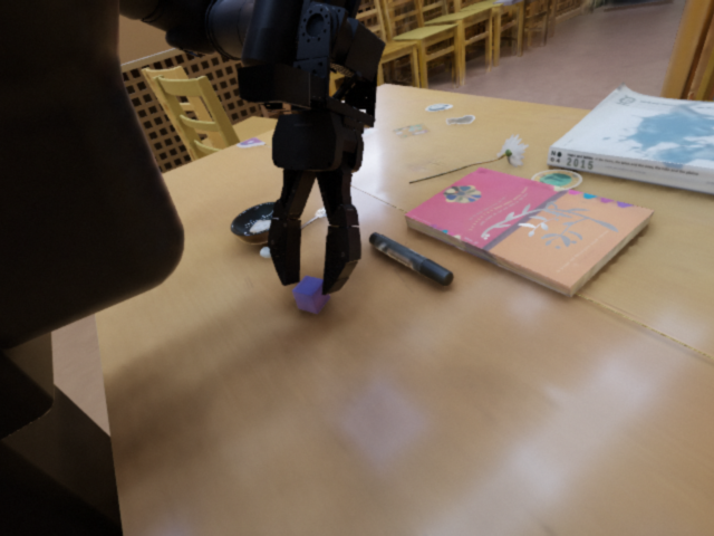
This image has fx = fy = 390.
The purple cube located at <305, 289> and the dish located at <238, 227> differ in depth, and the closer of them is the purple cube.
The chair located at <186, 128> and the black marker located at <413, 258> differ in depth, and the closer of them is the black marker.
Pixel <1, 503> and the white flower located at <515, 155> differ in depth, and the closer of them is pixel <1, 503>.
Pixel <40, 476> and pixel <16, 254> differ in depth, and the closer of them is pixel <16, 254>.
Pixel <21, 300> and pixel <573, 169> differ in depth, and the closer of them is pixel <21, 300>.
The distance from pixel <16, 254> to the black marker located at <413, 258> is 14.2 inches.
